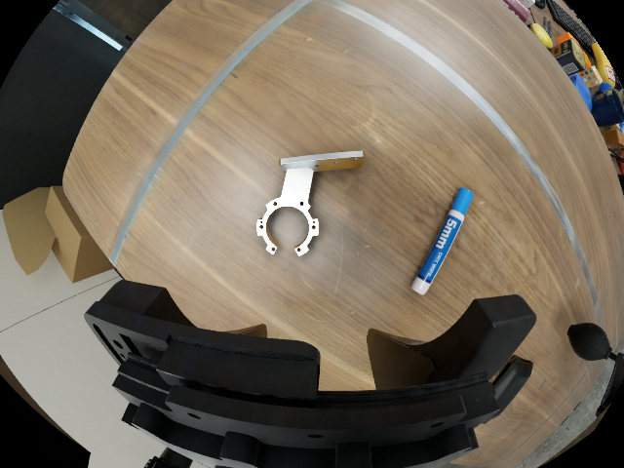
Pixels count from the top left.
From the lens, pixel (260,10) is about 7.9 in away.
In this image, the depth of pixel (400,420) is roughly 1.0 in.
The estimated depth of pixel (354,157) from the camera is 7.5 in.
Out of pixel (254,447) and pixel (438,71), closest to the camera is pixel (254,447).
The distance between the lens and pixel (290,95) is 8.5 in.
Pixel (438,71) and pixel (354,157) are 6.5 in apart.
The camera sees pixel (284,253) at a depth of 9.3 in.
